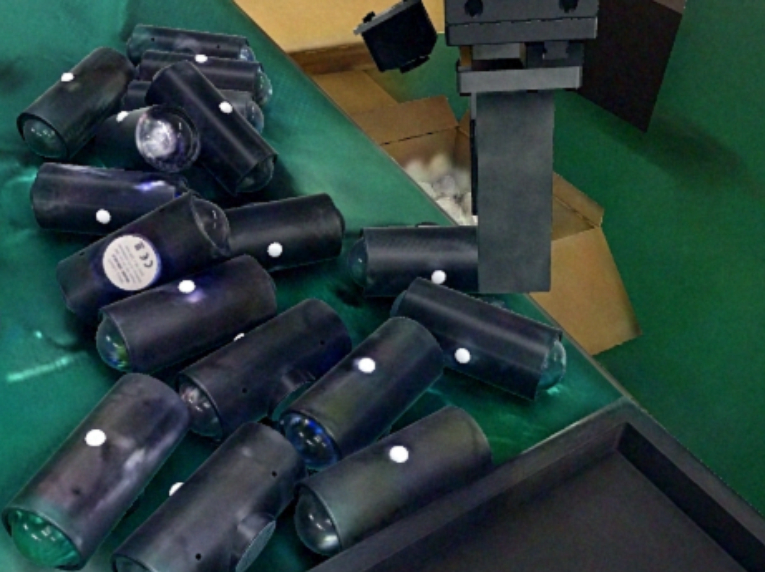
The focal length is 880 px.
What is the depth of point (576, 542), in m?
0.485
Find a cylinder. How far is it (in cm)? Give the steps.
Position in the image: (72, 126)
Edge pixels: (31, 150), (130, 62)
Apparent size = √((130 - 31)² + (150 - 62)²) = 132 px
True size ≈ 11.5 cm
Depth = focal length × true size / apparent size = 880 × 11.5 / 132 = 76.7 cm
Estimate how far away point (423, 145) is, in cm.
162.0
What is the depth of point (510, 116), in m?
0.287
